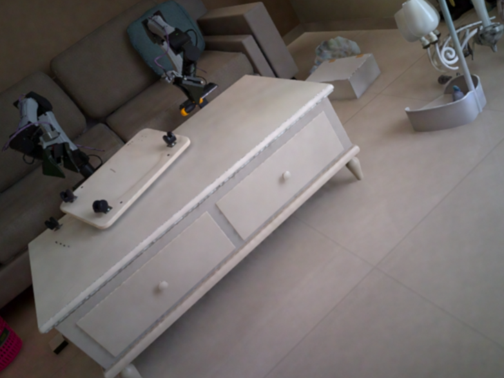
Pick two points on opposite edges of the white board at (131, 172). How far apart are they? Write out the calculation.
True span ≈ 49.6 cm
Edges: (74, 217), (180, 135)
Span in pixels = √((180 - 74)² + (217 - 135)²) = 134 px
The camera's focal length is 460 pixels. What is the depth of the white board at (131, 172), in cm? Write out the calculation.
Distance from the camera = focal length · true span / span in pixels = 460 · 49.6 / 134 = 170.3 cm
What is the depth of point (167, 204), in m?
1.513
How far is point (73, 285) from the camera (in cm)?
140.0
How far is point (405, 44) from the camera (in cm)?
261.5
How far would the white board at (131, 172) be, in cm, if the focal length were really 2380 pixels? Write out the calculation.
Distance from the camera = focal length · true span / span in pixels = 2380 · 49.6 / 134 = 881.0 cm
